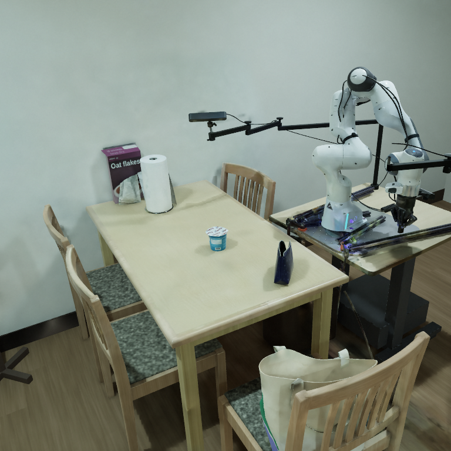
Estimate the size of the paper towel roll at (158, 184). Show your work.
Real span ≈ 30.5 cm
Edges: (154, 154), (162, 211)
Span in pixels = √((162 - 154)² + (211 - 154)²) = 58 px
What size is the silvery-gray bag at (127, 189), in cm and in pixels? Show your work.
Real span ≈ 14.5 cm
Edges: (126, 178), (130, 204)
Span in pixels = √((130 - 126)² + (204 - 178)²) = 26 px
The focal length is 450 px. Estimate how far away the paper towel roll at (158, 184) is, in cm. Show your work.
Depth = focal length × real span / span in pixels = 450 × 30.5 / 58 = 236.6 cm
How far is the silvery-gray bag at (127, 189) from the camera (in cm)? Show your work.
Depth = focal length × real span / span in pixels = 450 × 14.5 / 26 = 251.0 cm
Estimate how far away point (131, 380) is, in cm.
180.7
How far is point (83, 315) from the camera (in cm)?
263.4
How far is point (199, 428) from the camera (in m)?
1.794
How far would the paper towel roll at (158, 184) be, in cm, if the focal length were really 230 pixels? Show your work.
Depth = focal length × real span / span in pixels = 230 × 30.5 / 58 = 120.9 cm
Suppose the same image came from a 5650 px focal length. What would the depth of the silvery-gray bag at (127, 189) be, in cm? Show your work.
Depth = focal length × real span / span in pixels = 5650 × 14.5 / 26 = 3151.0 cm
